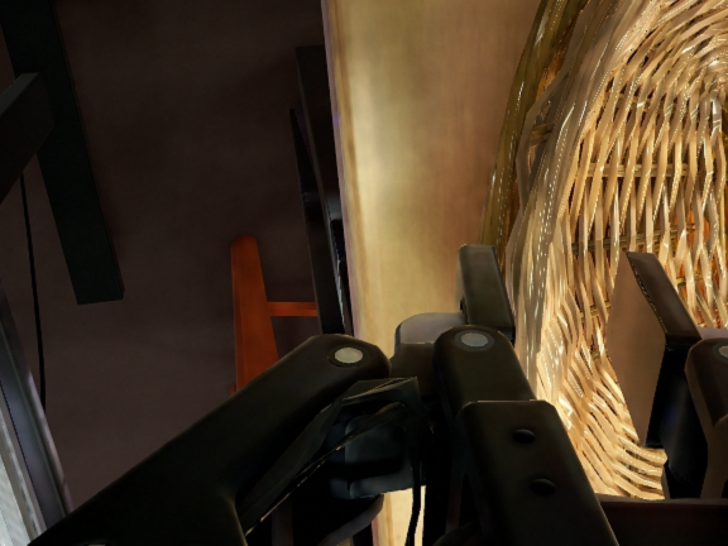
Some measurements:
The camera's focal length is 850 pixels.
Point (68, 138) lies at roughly 108.6 cm from the camera.
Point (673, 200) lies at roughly 22.5 cm from the camera.
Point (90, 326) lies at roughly 132.4 cm from the camera.
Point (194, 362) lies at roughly 137.2 cm from the camera.
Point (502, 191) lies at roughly 17.1 cm from the camera.
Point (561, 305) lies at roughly 22.8 cm from the camera.
